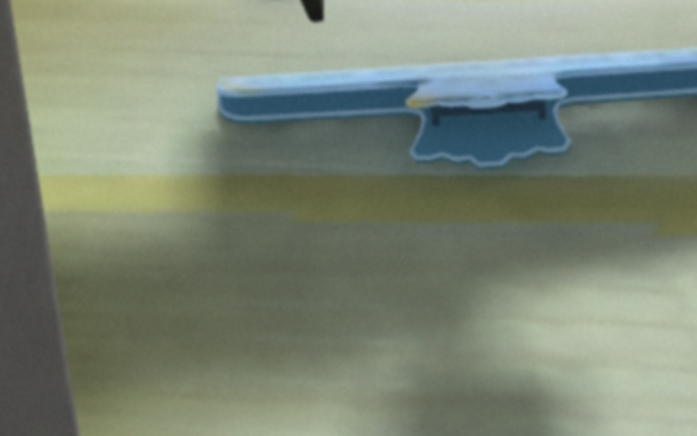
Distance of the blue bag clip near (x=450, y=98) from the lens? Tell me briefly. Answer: Looks like 100.7 cm.
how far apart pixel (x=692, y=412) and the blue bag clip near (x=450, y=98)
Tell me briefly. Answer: Just about 12.7 cm.
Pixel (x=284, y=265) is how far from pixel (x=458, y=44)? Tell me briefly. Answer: That's roughly 10.7 cm.
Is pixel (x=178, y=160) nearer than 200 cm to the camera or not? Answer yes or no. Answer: Yes
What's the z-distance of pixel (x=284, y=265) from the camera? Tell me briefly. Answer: Depth: 98.5 cm.
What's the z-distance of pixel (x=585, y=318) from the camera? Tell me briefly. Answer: Around 95.6 cm.
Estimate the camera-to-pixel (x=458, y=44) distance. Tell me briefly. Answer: Estimated at 106.1 cm.
